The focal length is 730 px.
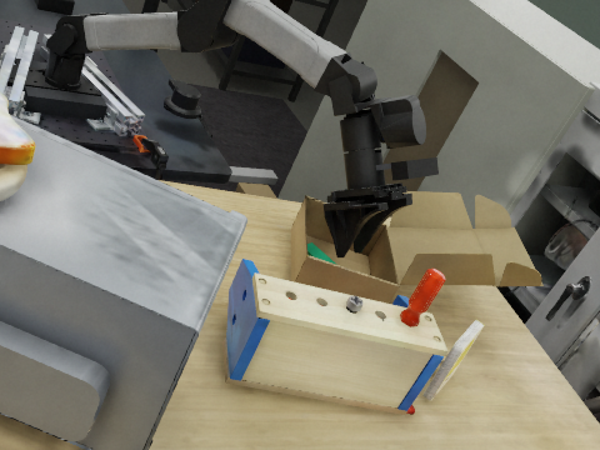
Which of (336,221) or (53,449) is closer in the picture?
(53,449)

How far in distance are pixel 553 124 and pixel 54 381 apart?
1.48 m

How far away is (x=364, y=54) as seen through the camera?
7.796 ft

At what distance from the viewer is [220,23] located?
1093mm

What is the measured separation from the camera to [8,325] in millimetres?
589

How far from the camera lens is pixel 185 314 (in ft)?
1.88

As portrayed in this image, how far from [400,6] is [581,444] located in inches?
60.61

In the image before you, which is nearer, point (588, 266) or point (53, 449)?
point (53, 449)

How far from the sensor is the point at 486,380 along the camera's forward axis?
1.09 metres

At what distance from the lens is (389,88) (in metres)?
2.27

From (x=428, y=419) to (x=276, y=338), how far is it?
0.26 meters

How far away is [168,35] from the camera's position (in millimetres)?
1152

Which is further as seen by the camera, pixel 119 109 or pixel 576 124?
pixel 576 124

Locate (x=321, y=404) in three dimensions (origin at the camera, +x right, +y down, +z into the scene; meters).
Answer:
(0.027, 0.225, 0.915)

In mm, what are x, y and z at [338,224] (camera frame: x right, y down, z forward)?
(57, -1, 1097)

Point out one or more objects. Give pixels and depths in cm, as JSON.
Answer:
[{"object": "white book", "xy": [460, 350], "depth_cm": 95.4}, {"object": "red toy screwdriver", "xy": [429, 281], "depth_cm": 87.8}]

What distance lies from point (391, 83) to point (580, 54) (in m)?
0.55

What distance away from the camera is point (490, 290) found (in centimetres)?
132.8
